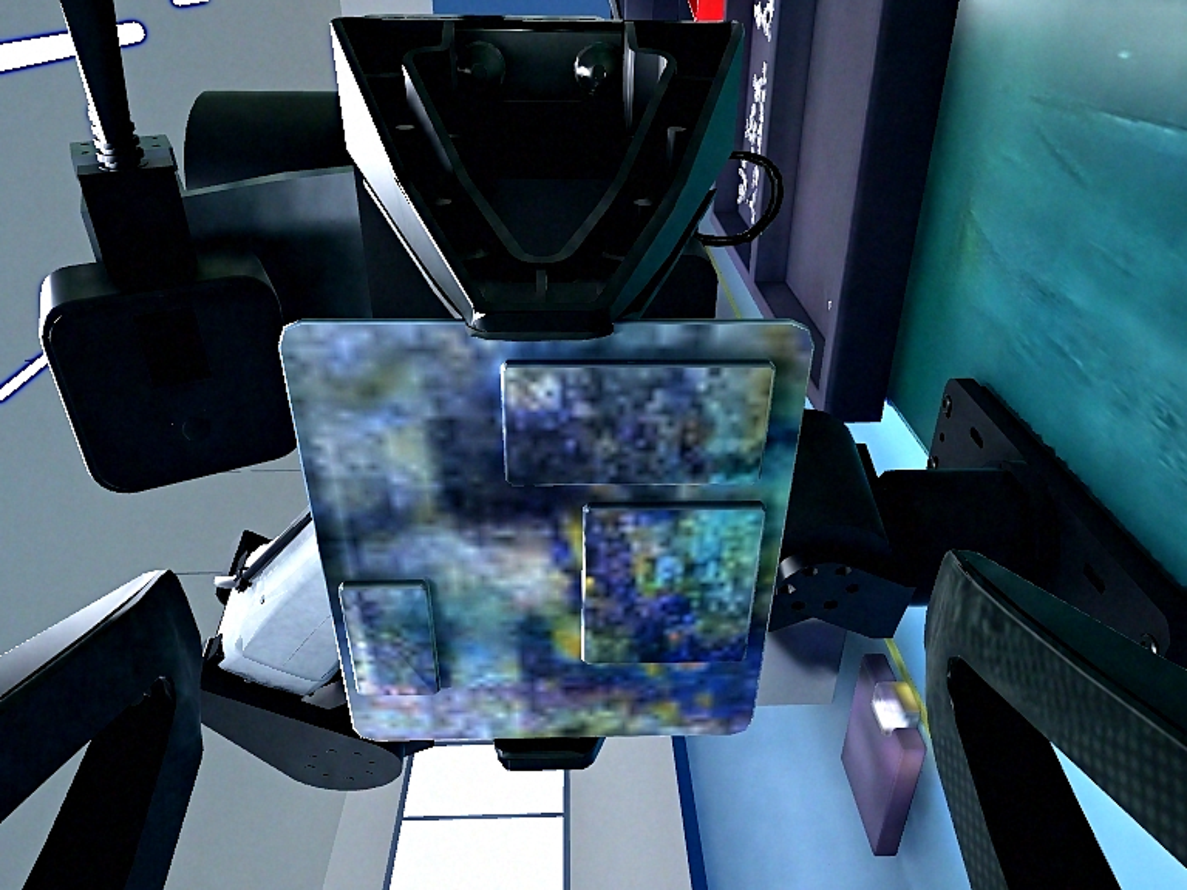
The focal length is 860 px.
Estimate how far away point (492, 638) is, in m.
0.115
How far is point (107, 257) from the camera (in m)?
0.163
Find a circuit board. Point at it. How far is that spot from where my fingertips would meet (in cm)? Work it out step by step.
Where the fingertips would meet: at (559, 608), depth ≈ 10.1 cm
Circuit board: at (546, 499), depth ≈ 10.3 cm
Forward = object depth - fingertip depth = 10.3 - 10.1 = 0.2 cm
Right of the fingertips ≈ -0.2 cm
Down from the fingertips ≈ -1.3 cm
Distance = sqrt(forward^2 + right^2 + down^2) = sqrt(0.2^2 + (-0.2)^2 + (-1.3)^2) = 1.3 cm
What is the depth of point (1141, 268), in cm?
32.8
